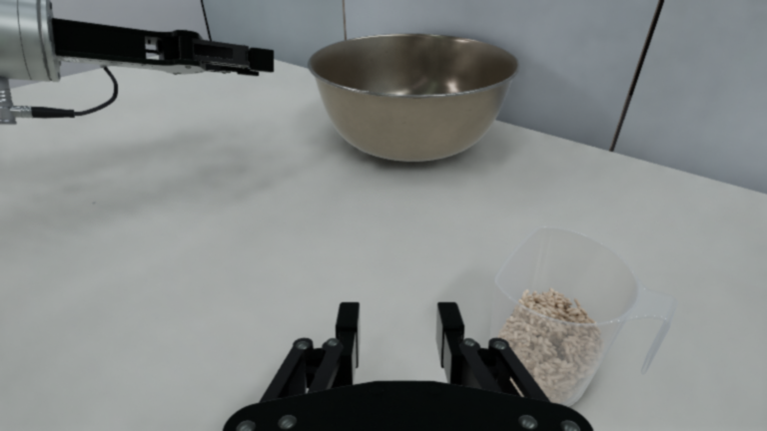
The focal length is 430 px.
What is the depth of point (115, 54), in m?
0.307
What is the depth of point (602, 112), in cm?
46.2
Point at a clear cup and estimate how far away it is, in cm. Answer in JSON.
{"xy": [589, 271], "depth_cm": 23.5}
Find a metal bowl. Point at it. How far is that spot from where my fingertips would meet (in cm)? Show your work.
Where the fingertips would meet: pixel (398, 325), depth: about 17.1 cm
Metal bowl: pixel (440, 80), depth: about 54.4 cm
Forward = object depth - fingertip depth = 54.4 - 17.1 = 37.3 cm
Right of the fingertips: about 6.7 cm
Down from the fingertips: about -21.7 cm
Total distance = sqrt(forward^2 + right^2 + down^2) = sqrt(37.3^2 + 6.7^2 + (-21.7)^2) = 43.7 cm
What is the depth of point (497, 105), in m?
0.413
